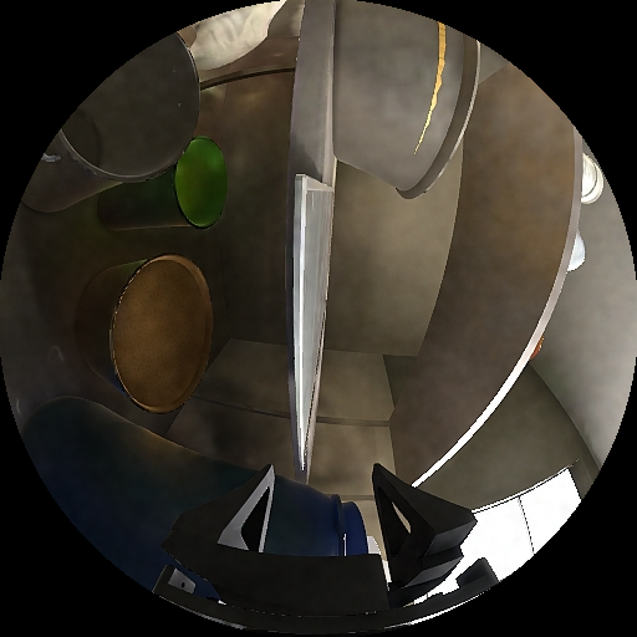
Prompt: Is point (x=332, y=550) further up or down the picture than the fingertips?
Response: down

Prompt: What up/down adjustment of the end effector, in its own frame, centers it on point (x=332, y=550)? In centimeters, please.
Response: 27.9 down

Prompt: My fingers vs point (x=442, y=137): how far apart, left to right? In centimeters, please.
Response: 15.3 right

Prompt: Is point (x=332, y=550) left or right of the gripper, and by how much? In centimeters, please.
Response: 2.0 right

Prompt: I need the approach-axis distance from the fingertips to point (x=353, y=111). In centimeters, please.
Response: 12.0

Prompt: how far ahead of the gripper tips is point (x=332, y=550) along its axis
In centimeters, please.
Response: 6.8

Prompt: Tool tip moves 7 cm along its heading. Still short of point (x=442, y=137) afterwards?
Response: yep

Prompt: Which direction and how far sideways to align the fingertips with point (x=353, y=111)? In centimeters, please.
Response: 4.4 right

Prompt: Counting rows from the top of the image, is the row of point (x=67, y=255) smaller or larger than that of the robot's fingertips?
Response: smaller

